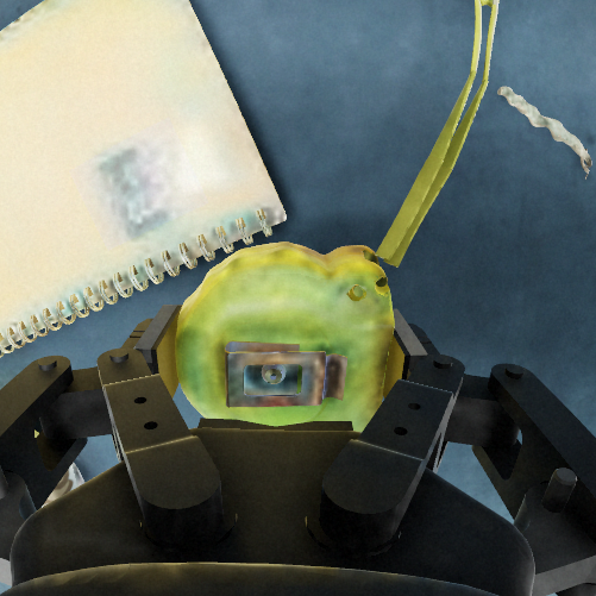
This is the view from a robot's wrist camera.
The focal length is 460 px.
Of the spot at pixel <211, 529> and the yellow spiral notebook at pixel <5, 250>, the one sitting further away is the yellow spiral notebook at pixel <5, 250>.
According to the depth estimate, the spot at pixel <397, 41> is 7 inches from the camera.
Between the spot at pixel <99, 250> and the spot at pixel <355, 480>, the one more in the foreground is the spot at pixel <355, 480>.
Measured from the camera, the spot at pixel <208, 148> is 7 inches away.
